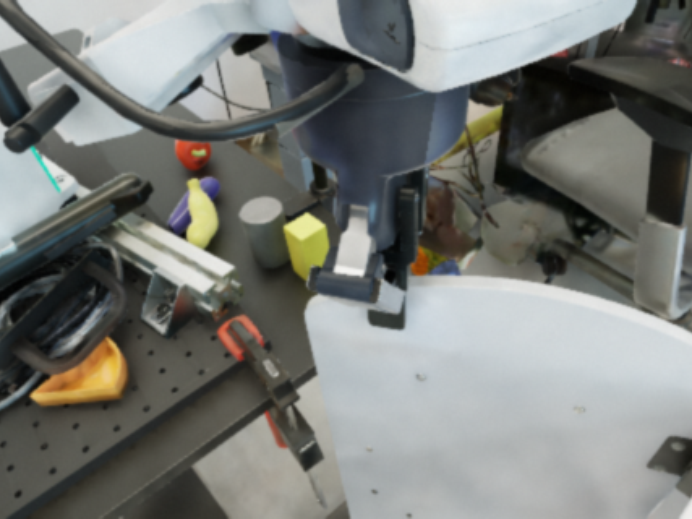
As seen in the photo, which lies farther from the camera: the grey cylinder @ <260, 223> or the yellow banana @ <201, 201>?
yellow banana
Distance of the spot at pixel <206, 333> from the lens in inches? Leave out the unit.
17.7
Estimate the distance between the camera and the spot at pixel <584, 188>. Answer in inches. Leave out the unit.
35.3
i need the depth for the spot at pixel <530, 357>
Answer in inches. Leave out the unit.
11.4
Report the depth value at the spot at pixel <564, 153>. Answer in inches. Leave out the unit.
37.8
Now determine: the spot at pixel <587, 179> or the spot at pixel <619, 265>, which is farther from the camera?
spot at pixel <619, 265>
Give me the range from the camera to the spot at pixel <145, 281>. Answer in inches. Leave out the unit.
20.0
